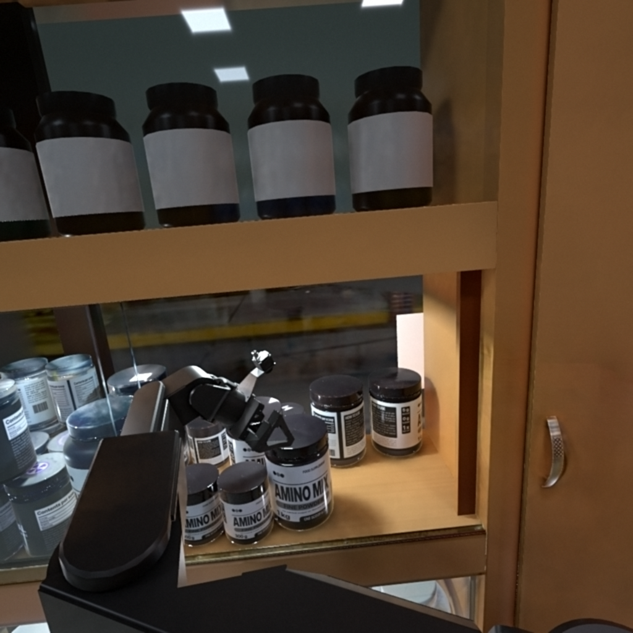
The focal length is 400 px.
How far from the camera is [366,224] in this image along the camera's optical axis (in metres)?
0.558

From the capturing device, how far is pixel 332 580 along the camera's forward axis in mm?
320

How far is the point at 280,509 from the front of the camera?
0.731 metres

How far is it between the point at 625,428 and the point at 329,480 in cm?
50.5

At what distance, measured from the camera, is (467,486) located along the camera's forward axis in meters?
0.728

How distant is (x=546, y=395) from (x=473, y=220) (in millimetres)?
299

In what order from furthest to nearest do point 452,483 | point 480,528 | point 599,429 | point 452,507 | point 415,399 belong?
point 415,399, point 452,483, point 452,507, point 480,528, point 599,429

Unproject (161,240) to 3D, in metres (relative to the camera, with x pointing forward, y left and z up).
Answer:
(0.550, 0.215, 0.106)

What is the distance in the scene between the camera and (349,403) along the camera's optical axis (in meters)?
0.872

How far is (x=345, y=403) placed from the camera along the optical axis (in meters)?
0.866

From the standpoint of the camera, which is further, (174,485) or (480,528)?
(480,528)

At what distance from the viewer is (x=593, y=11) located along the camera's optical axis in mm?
490

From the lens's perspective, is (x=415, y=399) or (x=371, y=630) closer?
(x=371, y=630)

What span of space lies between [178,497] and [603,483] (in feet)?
2.252

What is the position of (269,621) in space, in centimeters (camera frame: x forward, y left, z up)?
(28.1, 3.3, -21.6)

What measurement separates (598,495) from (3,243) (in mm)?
999

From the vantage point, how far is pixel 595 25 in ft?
1.619

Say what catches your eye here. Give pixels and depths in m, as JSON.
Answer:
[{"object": "large black tub", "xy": [392, 427], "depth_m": 0.905}, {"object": "small black tub", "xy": [238, 525], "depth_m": 0.702}]
